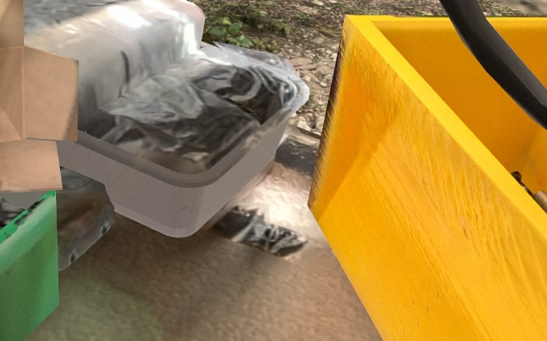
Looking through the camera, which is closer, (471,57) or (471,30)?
(471,30)

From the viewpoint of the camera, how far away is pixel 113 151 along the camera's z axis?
1.216 feet

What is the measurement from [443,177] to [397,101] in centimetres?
4.5

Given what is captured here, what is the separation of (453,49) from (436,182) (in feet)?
0.372

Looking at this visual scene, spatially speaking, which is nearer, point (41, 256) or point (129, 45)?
point (41, 256)

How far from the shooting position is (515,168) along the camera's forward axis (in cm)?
45.2

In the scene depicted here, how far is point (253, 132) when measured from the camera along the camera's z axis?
1.315ft

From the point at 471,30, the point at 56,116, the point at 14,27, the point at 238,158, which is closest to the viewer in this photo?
the point at 471,30

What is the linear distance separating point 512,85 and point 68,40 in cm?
30.3

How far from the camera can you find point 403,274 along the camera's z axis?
334 millimetres

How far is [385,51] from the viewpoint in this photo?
0.343 m

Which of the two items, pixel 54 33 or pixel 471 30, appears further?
pixel 54 33

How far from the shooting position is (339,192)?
15.41 inches

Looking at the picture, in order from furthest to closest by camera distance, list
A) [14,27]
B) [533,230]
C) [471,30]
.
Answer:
[14,27] → [533,230] → [471,30]

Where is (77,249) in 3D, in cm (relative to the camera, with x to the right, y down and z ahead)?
(-9.0, 3.7, 37.2)

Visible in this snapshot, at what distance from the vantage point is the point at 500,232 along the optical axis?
26.6cm

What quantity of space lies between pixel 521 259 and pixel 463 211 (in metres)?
0.036

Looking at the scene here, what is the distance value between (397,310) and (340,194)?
0.238 ft

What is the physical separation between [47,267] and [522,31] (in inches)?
10.07

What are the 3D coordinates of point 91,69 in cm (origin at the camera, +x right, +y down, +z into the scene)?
(-8.6, -4.8, 38.2)

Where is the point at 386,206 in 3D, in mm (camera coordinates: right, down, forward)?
(49, 16, 344)

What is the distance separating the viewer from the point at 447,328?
0.303m

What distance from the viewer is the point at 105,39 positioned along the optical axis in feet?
1.333
